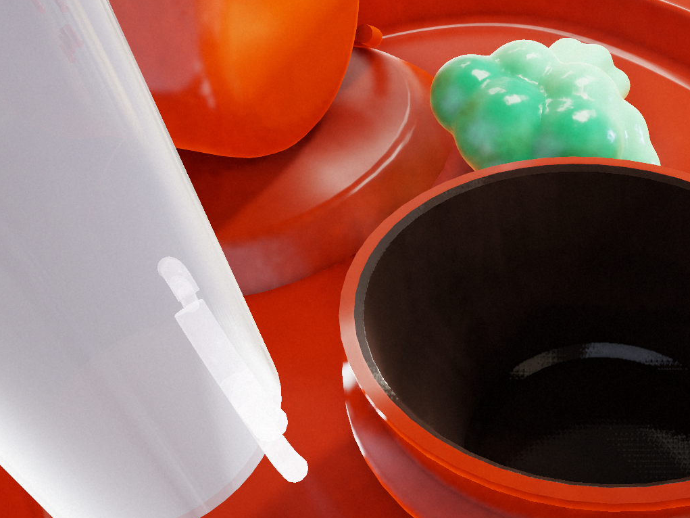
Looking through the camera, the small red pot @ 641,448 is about 16.8 cm away.
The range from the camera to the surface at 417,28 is 29.3 cm.
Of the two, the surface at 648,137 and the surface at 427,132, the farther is the surface at 427,132.
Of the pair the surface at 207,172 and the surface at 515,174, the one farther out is the surface at 207,172.
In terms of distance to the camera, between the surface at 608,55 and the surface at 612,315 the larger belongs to the surface at 608,55.
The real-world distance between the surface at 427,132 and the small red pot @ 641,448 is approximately 10.8 cm.
